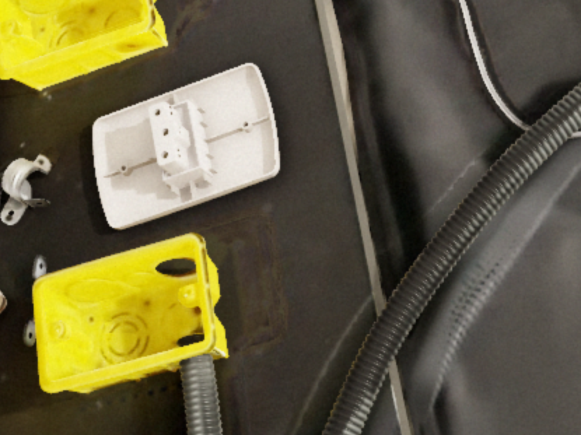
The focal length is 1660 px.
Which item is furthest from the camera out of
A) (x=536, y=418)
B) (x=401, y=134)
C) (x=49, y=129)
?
(x=49, y=129)

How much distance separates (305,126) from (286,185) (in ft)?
0.13

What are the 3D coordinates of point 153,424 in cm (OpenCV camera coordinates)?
(-8.0, 12.1, 97.2)

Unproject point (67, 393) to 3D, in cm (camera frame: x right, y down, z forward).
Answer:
(-13.3, 10.6, 99.8)

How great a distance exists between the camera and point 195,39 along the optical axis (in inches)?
41.21

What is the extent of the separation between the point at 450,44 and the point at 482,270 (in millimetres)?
146

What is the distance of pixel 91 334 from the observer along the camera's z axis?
3.291 ft

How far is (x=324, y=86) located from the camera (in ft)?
3.29

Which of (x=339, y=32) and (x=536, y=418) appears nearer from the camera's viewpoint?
(x=536, y=418)

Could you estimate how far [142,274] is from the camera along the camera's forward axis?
0.98 meters

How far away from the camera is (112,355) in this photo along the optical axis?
0.99 m

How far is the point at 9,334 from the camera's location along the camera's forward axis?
1025 millimetres

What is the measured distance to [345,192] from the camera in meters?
0.98

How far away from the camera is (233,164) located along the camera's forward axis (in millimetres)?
1004

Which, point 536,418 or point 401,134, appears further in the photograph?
point 401,134

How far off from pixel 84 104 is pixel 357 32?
0.18 meters

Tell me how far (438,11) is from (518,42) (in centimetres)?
5.4
